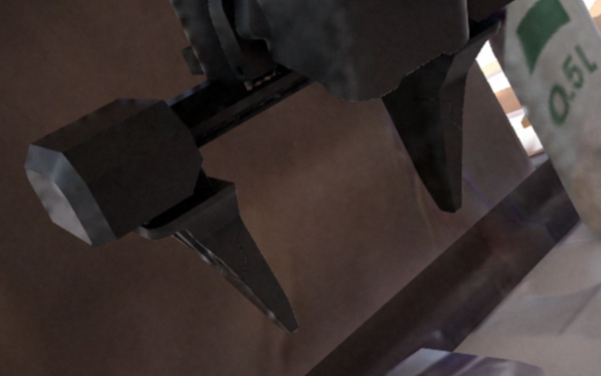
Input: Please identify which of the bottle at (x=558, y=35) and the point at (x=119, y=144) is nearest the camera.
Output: point at (x=119, y=144)
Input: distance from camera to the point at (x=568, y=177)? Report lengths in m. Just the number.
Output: 0.48
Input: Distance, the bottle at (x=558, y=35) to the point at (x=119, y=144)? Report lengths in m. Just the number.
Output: 0.32
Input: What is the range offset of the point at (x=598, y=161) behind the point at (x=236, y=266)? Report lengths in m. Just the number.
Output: 0.20
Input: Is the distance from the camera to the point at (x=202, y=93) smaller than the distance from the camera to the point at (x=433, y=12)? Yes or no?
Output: no
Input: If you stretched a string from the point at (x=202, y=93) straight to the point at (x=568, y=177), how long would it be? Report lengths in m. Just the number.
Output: 0.30
